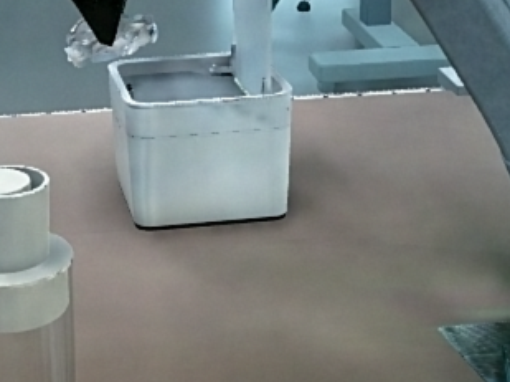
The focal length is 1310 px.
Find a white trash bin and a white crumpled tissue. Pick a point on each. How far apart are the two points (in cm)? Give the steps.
White trash bin: at (182, 148), depth: about 112.1 cm
White crumpled tissue: at (142, 33), depth: about 109.5 cm
Offset in the image plane: about 10.2 cm
Depth offset = 112.1 - 109.5 = 2.6 cm
Total distance = sqrt(offset in the image plane^2 + depth offset^2) = sqrt(10.2^2 + 2.6^2) = 10.5 cm
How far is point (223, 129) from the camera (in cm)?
112.0
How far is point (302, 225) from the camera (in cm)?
114.3
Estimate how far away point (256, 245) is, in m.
1.11
